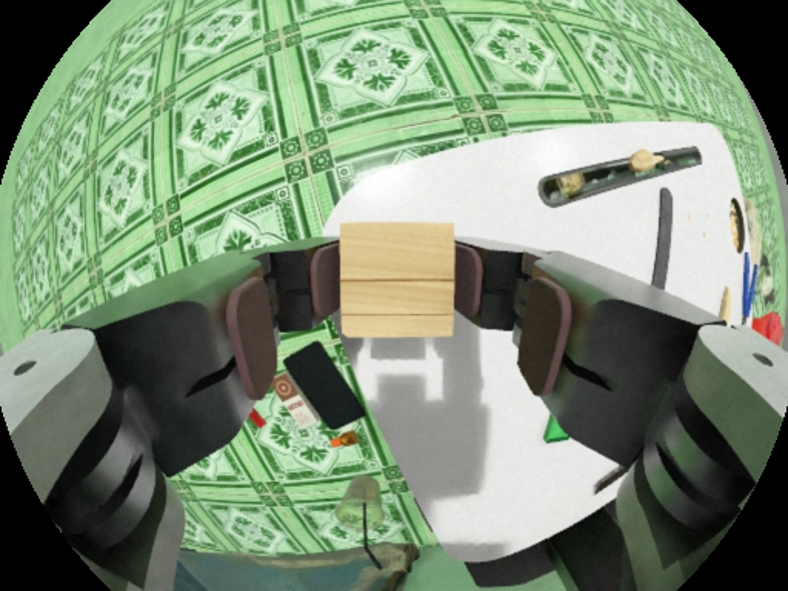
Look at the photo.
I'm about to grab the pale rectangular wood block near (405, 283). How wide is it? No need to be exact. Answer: 5 cm
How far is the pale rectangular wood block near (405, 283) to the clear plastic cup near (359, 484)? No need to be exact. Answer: 70 cm
